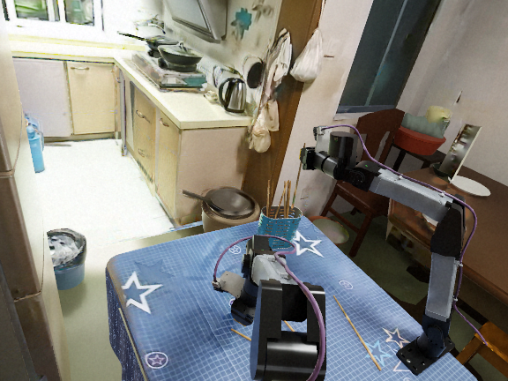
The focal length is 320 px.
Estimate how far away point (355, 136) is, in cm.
84.6
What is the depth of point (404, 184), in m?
0.790
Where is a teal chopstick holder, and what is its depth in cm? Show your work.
Position in the image: (276, 227)
Edge pixels: (260, 216), (298, 225)
Size in the image = sqrt((298 - 260)**2 + (225 - 216)**2) = 39 px
Real size ~ 14.5 cm
Depth = focal length * real size / size in the image = 320 * 14.5 / 39 = 119.0 cm
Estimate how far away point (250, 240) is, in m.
0.779
